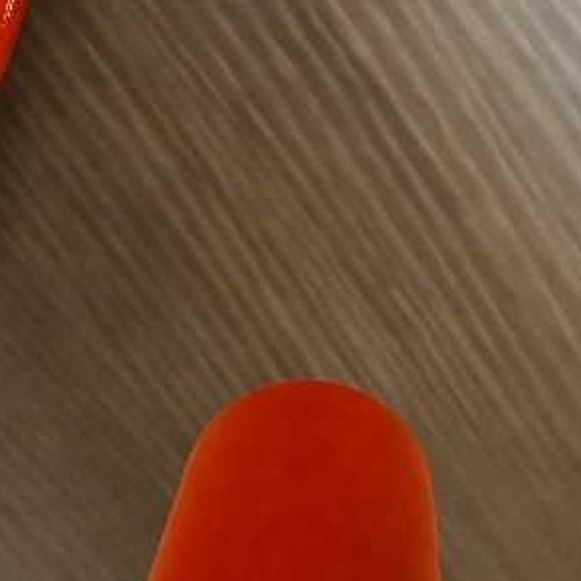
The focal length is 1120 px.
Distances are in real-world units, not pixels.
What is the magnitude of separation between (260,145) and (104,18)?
0.039 metres

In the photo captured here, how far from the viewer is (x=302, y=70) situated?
0.714ft

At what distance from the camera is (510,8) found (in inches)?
8.39

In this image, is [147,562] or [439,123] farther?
[147,562]

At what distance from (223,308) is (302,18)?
6.1 cm

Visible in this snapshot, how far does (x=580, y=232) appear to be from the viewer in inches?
8.91

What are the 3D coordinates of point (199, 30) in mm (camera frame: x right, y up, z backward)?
(-18, 50, -216)

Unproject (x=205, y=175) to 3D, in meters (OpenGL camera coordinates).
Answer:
(-0.017, 0.023, -0.224)

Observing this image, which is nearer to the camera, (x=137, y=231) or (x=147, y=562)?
(x=137, y=231)

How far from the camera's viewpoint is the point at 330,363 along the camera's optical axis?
0.774 feet

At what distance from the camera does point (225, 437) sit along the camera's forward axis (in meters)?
0.145

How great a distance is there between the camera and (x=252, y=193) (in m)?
0.225

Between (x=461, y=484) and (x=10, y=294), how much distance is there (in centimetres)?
10.3

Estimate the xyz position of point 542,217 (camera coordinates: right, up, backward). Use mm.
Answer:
(51, 15, -225)

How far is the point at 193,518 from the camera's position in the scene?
0.130 metres

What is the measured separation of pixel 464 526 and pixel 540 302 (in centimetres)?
5.3

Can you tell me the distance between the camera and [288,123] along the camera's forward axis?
0.725ft

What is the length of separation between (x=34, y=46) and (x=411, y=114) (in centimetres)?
7.5

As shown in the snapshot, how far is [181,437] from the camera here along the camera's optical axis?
0.241 m

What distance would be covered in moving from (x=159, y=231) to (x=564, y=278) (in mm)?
83
